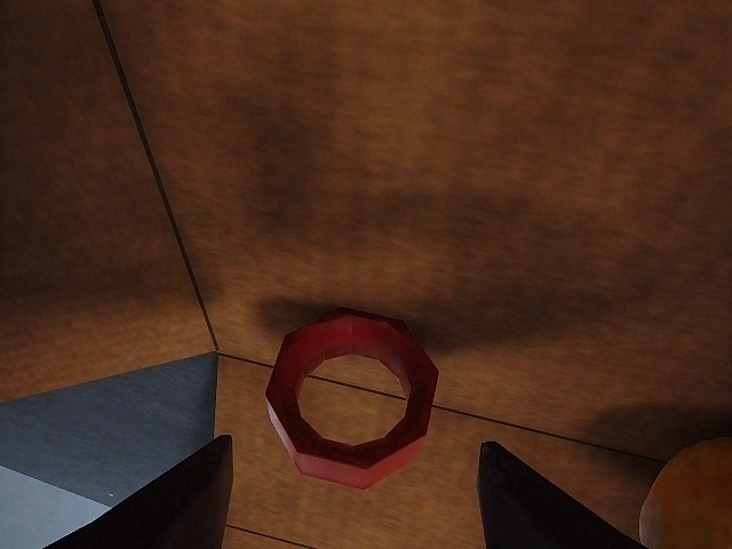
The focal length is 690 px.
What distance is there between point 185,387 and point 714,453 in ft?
0.502

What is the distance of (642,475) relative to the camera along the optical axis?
17.5 centimetres

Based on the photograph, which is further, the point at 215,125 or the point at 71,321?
the point at 71,321

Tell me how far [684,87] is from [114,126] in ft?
0.267

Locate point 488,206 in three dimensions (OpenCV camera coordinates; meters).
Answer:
(0.019, -0.010, 0.105)

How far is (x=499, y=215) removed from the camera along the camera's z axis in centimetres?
10.7

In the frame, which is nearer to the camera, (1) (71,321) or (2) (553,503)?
(2) (553,503)

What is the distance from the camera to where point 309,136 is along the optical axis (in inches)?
4.01

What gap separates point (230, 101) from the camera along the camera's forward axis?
0.100m

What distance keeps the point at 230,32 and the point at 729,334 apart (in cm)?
9.5

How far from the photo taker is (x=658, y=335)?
0.124 meters

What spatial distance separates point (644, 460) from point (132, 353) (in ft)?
0.428

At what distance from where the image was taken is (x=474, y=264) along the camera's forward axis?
0.120 m

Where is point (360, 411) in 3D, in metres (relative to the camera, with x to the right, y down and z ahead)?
(-0.001, 0.036, 0.182)

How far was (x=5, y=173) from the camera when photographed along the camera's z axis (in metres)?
0.110

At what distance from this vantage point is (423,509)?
0.638 ft

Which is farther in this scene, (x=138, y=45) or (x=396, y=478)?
(x=396, y=478)

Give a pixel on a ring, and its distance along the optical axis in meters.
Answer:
(364,327), 0.143 meters
